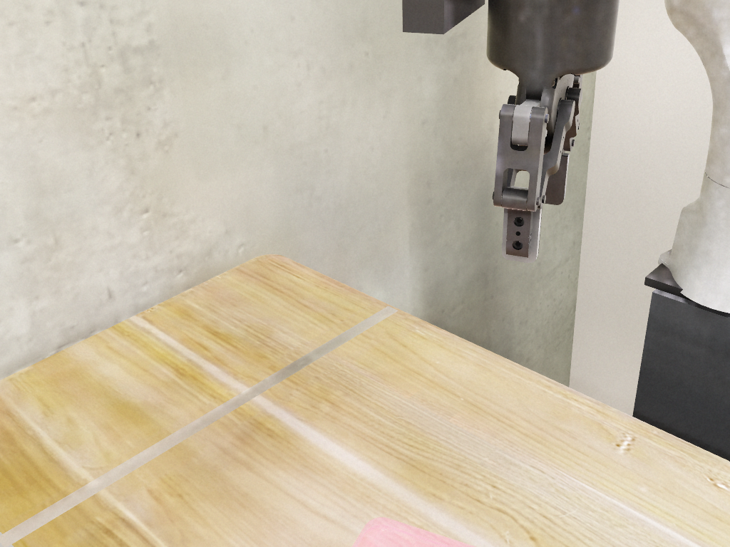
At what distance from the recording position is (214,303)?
961 millimetres

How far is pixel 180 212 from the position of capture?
95.2 cm

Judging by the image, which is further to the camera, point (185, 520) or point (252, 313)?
point (252, 313)

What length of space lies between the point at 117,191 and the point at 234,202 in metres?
0.17

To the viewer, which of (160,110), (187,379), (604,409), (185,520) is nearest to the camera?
(185,520)

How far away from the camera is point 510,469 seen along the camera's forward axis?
2.281 feet

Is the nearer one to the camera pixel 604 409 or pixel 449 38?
pixel 604 409

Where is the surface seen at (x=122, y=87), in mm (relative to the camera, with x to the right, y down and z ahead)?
(-261, -199, 848)

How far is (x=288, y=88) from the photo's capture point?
1017mm

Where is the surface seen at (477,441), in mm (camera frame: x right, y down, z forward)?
(104, 155, 728)

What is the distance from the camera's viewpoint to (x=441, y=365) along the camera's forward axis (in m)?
0.83

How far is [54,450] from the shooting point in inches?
29.22

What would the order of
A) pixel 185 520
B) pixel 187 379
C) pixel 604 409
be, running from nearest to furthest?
1. pixel 185 520
2. pixel 604 409
3. pixel 187 379

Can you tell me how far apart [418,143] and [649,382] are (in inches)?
19.83

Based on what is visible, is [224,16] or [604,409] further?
[224,16]

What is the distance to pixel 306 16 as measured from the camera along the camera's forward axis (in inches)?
39.49

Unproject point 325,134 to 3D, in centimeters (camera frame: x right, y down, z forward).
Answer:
(-5.5, -19.2, 109.0)

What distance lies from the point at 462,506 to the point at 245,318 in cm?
37.6

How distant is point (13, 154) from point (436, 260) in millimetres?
768

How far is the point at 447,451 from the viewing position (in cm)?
71.8

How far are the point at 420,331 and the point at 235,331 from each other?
212 mm

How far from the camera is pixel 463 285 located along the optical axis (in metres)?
1.47

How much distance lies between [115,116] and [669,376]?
721mm
